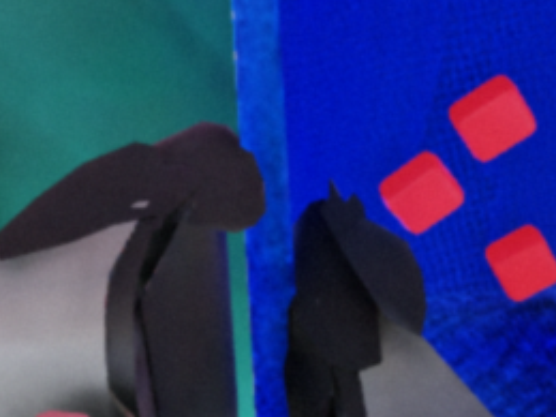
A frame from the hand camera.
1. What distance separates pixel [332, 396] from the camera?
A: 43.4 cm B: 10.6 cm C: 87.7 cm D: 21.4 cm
B
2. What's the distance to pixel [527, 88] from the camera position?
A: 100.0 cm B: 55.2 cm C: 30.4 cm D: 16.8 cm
D
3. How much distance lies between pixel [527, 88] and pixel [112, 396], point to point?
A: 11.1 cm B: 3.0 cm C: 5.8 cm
A
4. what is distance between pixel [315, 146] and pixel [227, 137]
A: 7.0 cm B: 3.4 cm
A
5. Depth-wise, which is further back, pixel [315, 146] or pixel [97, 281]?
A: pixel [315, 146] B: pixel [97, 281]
A
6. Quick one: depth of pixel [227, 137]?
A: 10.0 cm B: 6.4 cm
A
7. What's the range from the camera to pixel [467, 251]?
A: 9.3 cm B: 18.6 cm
B
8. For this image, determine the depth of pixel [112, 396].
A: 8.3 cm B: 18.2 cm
A
